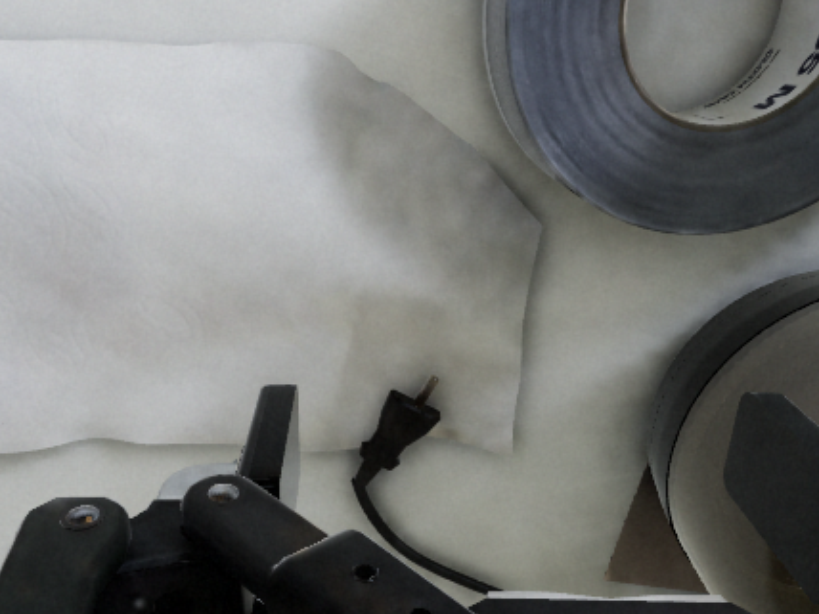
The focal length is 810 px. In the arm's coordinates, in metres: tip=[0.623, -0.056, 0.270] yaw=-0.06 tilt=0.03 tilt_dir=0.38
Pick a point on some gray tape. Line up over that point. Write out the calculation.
Gray tape: at (802, 127)
Going straight down, the gripper lands at: (423, 221)
Error right in the image ≈ 0.127 m
Error up in the image ≈ 0.043 m
Image right, in the arm's axes = (cos(yaw), sin(yaw)) = (cos(-0.06), sin(-0.06)) = (0.998, -0.060)
Image up, in the arm's axes = (-sin(yaw), cos(yaw)) = (0.060, 0.998)
Move = error right × image right + error up × image up = 0.127 × (0.998, -0.060) + 0.043 × (0.060, 0.998) = (0.129, 0.035) m
Target = tip + move = (0.623, -0.056) + (0.129, 0.035) = (0.752, -0.021) m
Length of the move = √(0.129² + 0.035²) = 0.134 m
Already lined up (within 0.02 m)? 0.134 ≥ 0.02, so no
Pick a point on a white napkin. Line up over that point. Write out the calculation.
White napkin: at (154, 165)
Going straight down, the gripper lands at: (423, 221)
Error right in the image ≈ -0.107 m
Error up in the image ≈ 0.022 m
Image right, in the arm's axes = (cos(yaw), sin(yaw)) = (cos(-0.06), sin(-0.06)) = (0.998, -0.060)
Image up, in the arm's axes = (-sin(yaw), cos(yaw)) = (0.060, 0.998)
Move = error right × image right + error up × image up = -0.107 × (0.998, -0.060) + 0.022 × (0.060, 0.998) = (-0.105, 0.028) m
Target = tip + move = (0.623, -0.056) + (-0.105, 0.028) = (0.518, -0.028) m
Length of the move = √((-0.105)² + 0.028²) = 0.109 m
Already lined up (within 0.02 m)? 0.109 ≥ 0.02, so no
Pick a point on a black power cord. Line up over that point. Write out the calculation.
Black power cord: at (397, 433)
Going straight down, the gripper lands at: (423, 221)
Error right in the image ≈ -0.008 m
Error up in the image ≈ -0.095 m
Image right, in the arm's axes = (cos(yaw), sin(yaw)) = (cos(-0.06), sin(-0.06)) = (0.998, -0.060)
Image up, in the arm's axes = (-sin(yaw), cos(yaw)) = (0.060, 0.998)
Move = error right × image right + error up × image up = -0.008 × (0.998, -0.060) + (-0.095) × (0.060, 0.998) = (-0.014, -0.094) m
Target = tip + move = (0.623, -0.056) + (-0.014, -0.094) = (0.609, -0.150) m
Length of the move = √((-0.014)² + (-0.094)²) = 0.095 m
Already lined up (within 0.02 m)? 0.095 ≥ 0.02, so no
